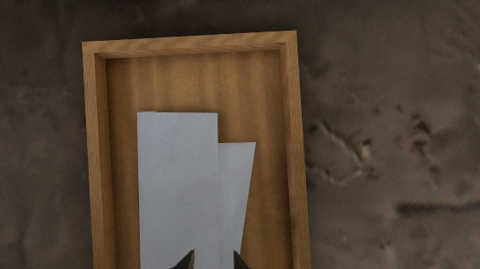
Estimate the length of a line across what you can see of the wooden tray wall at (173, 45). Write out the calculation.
True size ≈ 14.9 cm
Endpoints: (82, 50), (296, 39)
Size in pixels = sqrt((296 - 82)^2 + (50 - 39)^2) = 214 px
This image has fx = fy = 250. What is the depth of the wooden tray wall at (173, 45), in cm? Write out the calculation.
Depth = focal length * true size / size in pixels = 250 * 14.9 / 214 = 17.4 cm
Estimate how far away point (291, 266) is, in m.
0.190
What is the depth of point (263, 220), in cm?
19.0
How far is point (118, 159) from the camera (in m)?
0.190
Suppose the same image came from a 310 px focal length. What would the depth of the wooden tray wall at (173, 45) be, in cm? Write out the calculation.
Depth = focal length * true size / size in pixels = 310 * 14.9 / 214 = 21.6 cm
